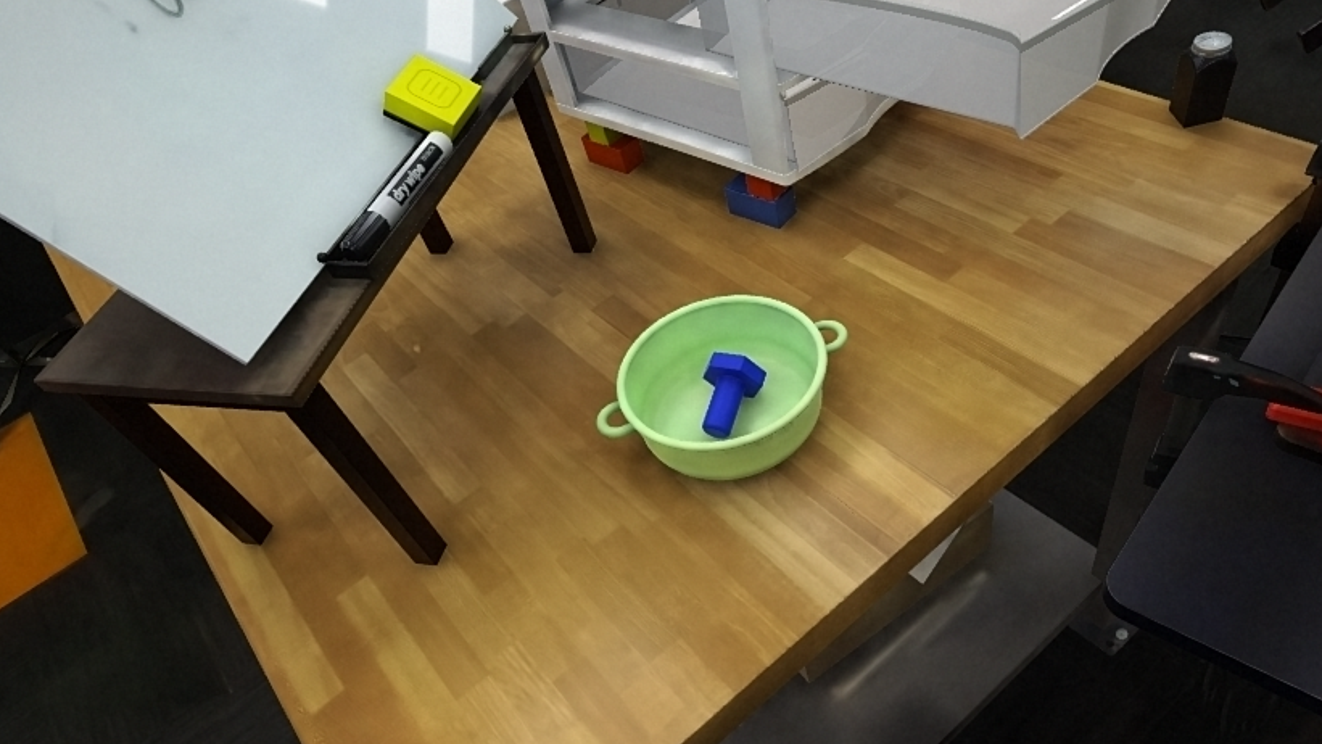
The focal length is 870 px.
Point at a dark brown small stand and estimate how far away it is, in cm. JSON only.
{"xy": [158, 363], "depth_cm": 53.1}
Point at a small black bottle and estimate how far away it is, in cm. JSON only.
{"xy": [1197, 81], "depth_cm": 75.0}
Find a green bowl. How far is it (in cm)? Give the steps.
Pixel: (673, 414)
Opposite edges: (628, 349), (817, 418)
Apparent span = √((817 − 628)² + (418 − 349)²) = 201 px
Actual span ≈ 15.5 cm
Distance = focal length × actual span / apparent span = 870 × 15.5 / 201 = 67.1 cm
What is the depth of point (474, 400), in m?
0.752
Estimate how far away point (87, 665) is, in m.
1.604
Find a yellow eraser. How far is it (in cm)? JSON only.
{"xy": [430, 92], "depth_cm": 60.2}
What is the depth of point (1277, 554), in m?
0.523
